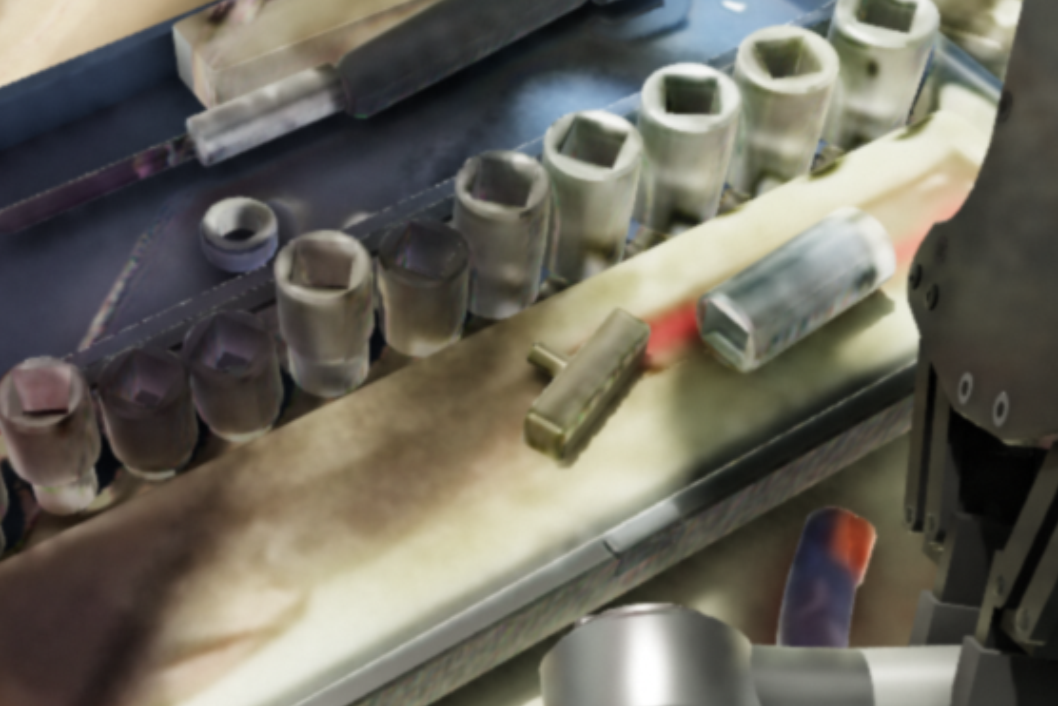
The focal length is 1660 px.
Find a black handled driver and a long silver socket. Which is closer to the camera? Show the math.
Black handled driver: at (499, 8), depth ≈ 45.3 cm
Long silver socket: at (805, 278), depth ≈ 37.4 cm
Compare the depths: 37.4 < 45.3
Answer: long silver socket
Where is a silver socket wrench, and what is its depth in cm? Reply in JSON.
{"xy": [733, 687], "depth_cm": 25.6}
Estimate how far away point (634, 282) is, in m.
0.401
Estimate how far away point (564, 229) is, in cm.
40.3
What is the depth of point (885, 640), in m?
0.364
